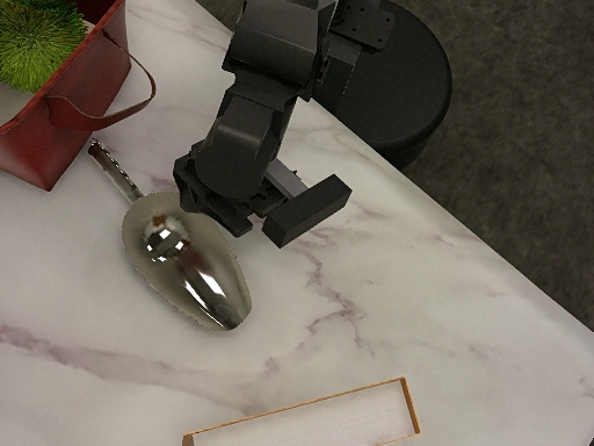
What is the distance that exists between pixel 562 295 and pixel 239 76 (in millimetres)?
1359

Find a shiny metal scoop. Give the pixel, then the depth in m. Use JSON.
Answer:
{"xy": [193, 283], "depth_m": 0.816}

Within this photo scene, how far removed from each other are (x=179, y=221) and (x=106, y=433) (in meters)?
0.253

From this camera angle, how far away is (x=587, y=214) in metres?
1.830

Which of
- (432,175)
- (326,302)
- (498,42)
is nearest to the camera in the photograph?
(326,302)

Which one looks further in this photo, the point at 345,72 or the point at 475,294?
the point at 345,72

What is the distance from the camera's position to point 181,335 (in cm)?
81.1

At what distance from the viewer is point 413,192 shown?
945mm

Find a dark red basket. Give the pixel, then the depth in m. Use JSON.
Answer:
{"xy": [58, 121], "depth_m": 0.732}

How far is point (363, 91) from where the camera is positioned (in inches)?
63.16

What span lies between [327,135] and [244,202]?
31.0cm

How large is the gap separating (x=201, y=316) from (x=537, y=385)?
1.357 feet

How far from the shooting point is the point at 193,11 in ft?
3.285

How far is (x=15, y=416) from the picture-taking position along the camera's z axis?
0.749 metres

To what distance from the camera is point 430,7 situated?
2019 millimetres

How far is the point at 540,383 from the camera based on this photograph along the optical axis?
2.817 feet

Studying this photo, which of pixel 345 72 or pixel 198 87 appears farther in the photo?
pixel 345 72

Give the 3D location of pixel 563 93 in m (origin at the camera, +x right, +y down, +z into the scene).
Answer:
(0.740, -0.360, 1.974)

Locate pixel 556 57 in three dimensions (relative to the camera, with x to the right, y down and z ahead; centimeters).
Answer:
(73.8, -47.1, 202.2)
